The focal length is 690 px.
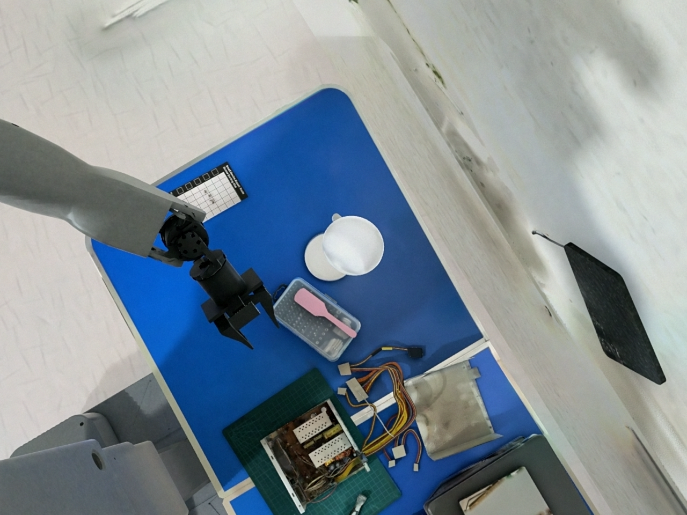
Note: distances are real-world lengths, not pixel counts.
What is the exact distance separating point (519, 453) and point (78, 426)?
3.294 ft

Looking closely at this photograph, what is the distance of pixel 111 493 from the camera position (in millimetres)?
866

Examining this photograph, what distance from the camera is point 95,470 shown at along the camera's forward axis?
859mm

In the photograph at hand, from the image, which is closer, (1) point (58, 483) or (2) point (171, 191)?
(1) point (58, 483)

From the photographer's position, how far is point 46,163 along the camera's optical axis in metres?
0.909

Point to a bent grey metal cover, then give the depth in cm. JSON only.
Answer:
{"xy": [452, 416], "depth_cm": 131.9}

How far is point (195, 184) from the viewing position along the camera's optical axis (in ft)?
4.576

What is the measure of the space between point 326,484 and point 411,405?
0.221 metres

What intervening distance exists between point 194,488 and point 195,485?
0.089 feet

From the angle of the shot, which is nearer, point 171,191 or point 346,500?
point 346,500

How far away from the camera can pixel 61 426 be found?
1.623m

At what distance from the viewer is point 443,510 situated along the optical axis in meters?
1.242

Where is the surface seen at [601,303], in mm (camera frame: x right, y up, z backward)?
(460, -83, -1225)

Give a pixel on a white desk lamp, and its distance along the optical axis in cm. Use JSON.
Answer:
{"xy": [357, 237], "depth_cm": 114.4}

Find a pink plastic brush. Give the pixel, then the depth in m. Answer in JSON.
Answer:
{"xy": [309, 304], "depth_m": 1.288}

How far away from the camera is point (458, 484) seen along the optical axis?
4.129 ft

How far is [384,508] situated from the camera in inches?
50.66

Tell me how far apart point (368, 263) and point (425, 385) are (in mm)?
330

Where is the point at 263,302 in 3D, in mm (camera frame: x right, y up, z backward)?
(-125, -71, -1077)

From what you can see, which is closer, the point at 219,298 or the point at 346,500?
the point at 219,298
